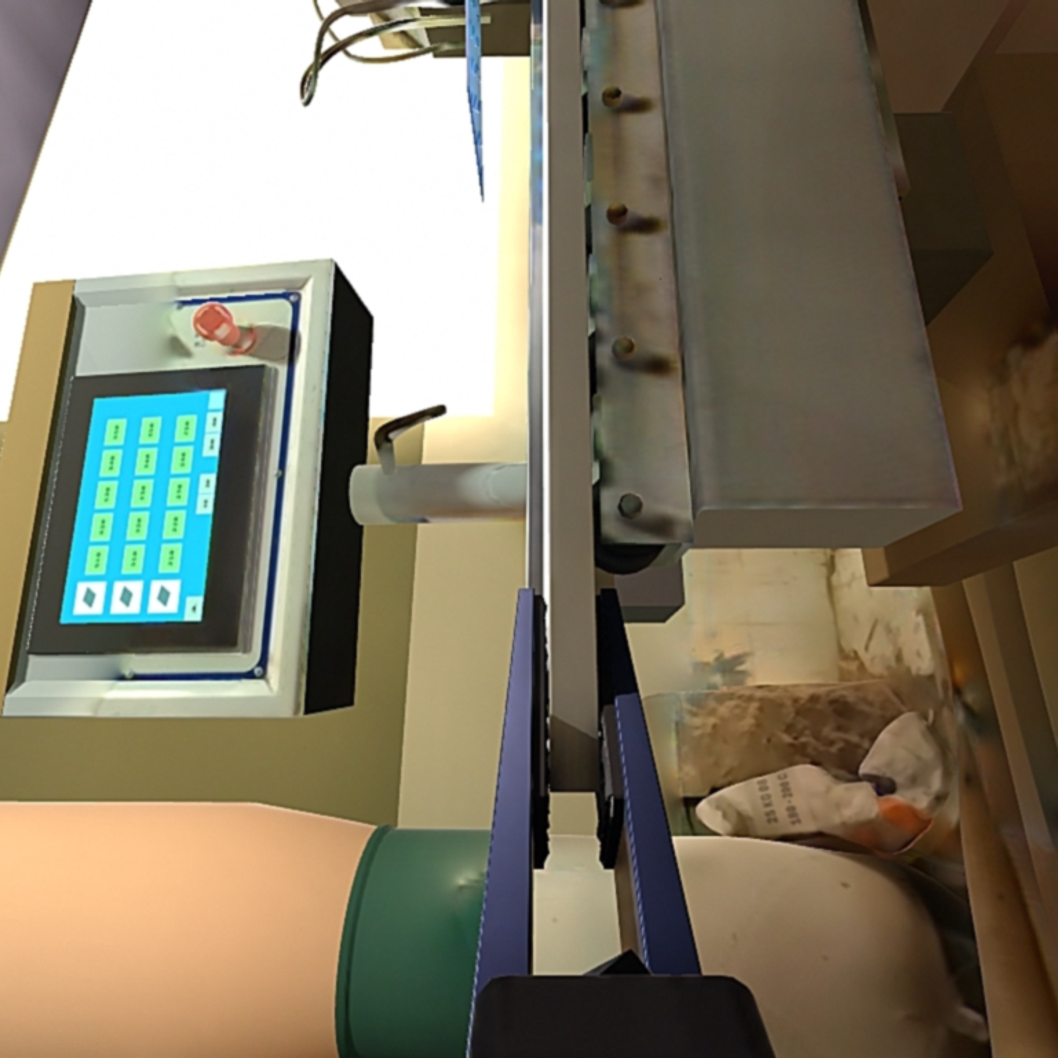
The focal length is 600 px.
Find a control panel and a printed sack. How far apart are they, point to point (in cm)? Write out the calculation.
Control panel: pixel (287, 339), depth: about 59.4 cm
Printed sack: pixel (918, 787), depth: about 135.3 cm
Offset across the image: about 133.9 cm
Depth offset = 135.3 - 59.4 = 75.9 cm
Total distance = sqrt(offset across the image^2 + depth offset^2) = sqrt(133.9^2 + 75.9^2) = 153.9 cm
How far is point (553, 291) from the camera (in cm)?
14.1
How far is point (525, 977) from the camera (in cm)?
5.1
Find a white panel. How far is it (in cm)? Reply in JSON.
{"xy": [569, 393], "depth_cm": 13.3}
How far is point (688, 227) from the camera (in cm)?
18.3
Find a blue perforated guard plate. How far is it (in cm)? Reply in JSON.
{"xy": [475, 102], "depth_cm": 38.7}
